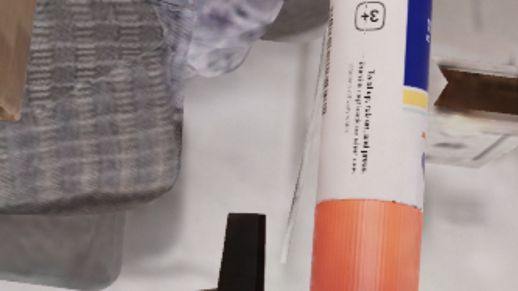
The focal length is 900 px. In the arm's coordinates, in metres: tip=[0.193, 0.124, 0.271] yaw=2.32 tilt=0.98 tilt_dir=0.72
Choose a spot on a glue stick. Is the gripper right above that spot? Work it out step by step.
Glue stick: at (367, 49)
Where the gripper would land: above the image
Offset right in the image ≈ -0.008 m
Offset up in the image ≈ -0.038 m
Image right, in the arm's axes = (cos(yaw), sin(yaw)) = (cos(2.32), sin(2.32)) = (-0.681, 0.732)
Image up, in the arm's axes = (-sin(yaw), cos(yaw)) = (-0.732, -0.681)
Move = offset right × image right + offset up × image up = -0.008 × (-0.681, 0.732) + (-0.038) × (-0.732, -0.681) = (0.033, 0.020) m
Goal = tip + move = (0.193, 0.124) + (0.033, 0.020) = (0.226, 0.144) m
Length of the move = √(0.033² + 0.020²) = 0.039 m
Lined up (within 0.02 m)? 0.039 ≥ 0.02, so no
